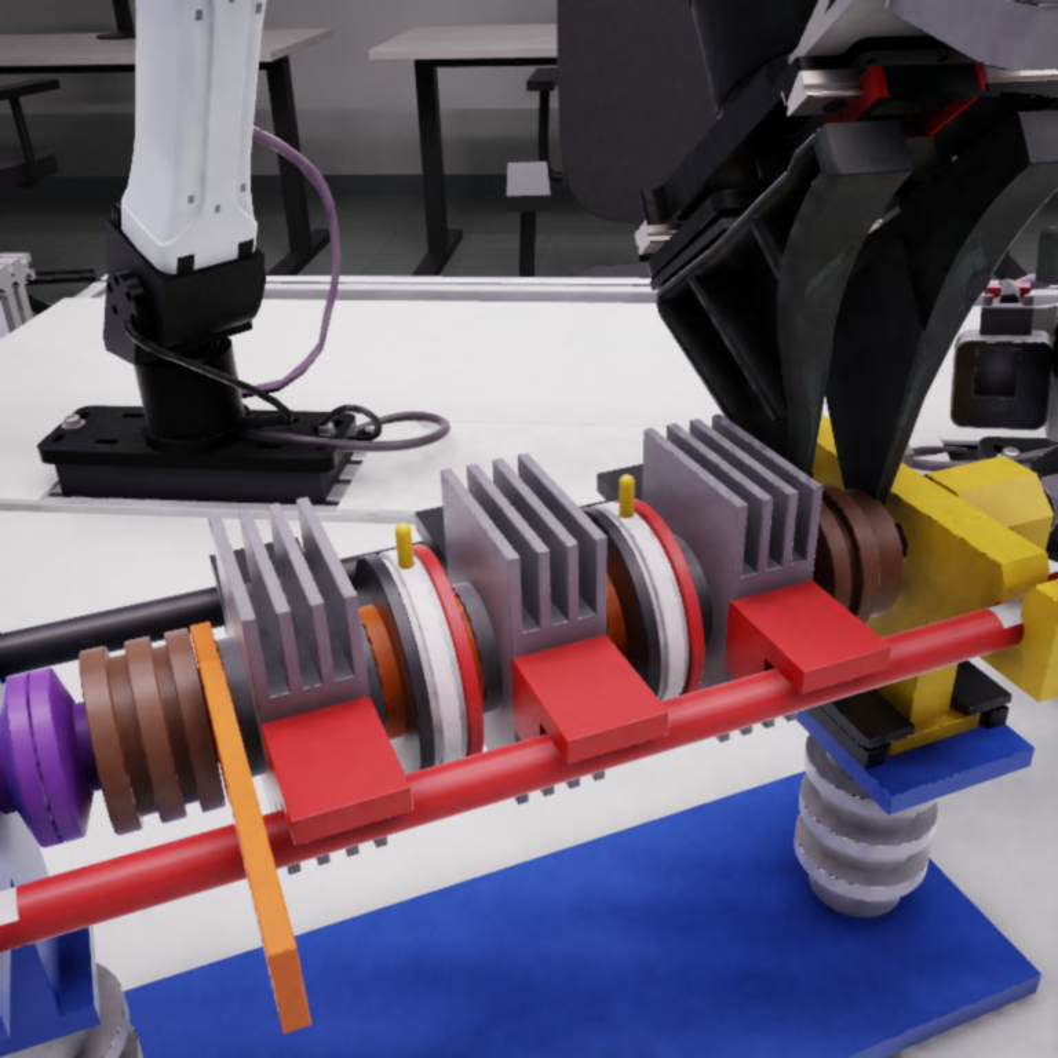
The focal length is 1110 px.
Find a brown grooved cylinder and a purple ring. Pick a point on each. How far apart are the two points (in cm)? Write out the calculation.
Brown grooved cylinder: at (142, 700), depth ~ 25.6 cm
Purple ring: at (70, 725), depth ~ 26.0 cm
Gap in the image plane ~ 1.9 cm
Depth gap = 26.0 - 25.6 = 0.4 cm
Straight-line distance = sqrt(gap in the image plane**2 + depth gap**2) = sqrt(1.9**2 + 0.4**2) = 1.9 cm
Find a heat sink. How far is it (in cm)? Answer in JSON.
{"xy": [289, 639], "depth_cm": 24.9}
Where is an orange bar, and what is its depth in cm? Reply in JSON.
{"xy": [245, 809], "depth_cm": 21.4}
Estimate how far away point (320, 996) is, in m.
0.39
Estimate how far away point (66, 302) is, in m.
1.09
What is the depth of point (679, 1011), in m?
0.38
